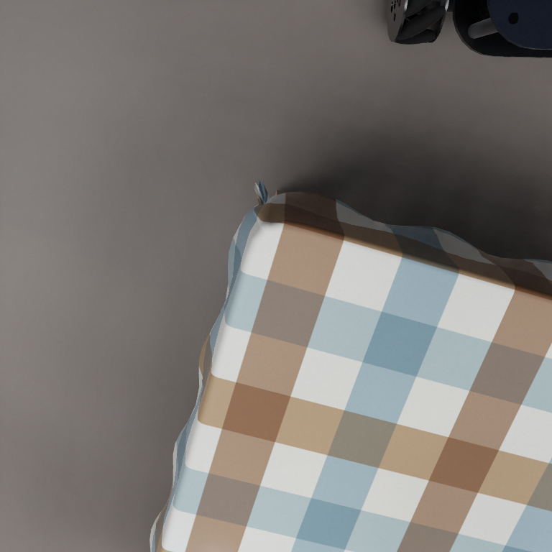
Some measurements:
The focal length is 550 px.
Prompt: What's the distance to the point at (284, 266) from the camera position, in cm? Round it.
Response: About 58 centimetres.

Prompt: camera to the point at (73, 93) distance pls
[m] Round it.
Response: About 0.95 metres.

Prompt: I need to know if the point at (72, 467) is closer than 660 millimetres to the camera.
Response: No.

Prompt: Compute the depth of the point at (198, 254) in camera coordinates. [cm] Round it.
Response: About 103 centimetres.

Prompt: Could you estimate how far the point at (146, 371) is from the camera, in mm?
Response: About 1109 millimetres.

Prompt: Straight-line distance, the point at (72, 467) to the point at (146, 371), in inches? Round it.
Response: About 11 inches.

